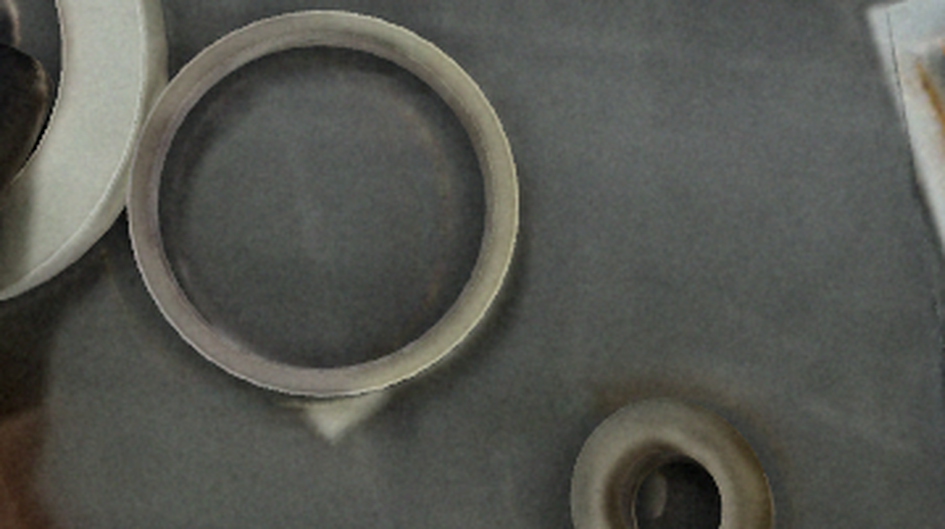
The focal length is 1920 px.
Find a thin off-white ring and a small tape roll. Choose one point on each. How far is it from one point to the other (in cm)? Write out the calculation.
Thin off-white ring: pixel (143, 164), depth ≈ 46.1 cm
Small tape roll: pixel (601, 464), depth ≈ 43.1 cm
Offset in the image plane ≈ 12.3 cm
Depth offset = 46.1 − 43.1 = 3.0 cm
Total distance = √(offset in the image plane² + depth offset²) = √(12.3² + 3.0²) = 12.7 cm
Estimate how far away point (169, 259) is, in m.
0.483
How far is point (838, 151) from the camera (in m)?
0.465
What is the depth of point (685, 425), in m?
0.432
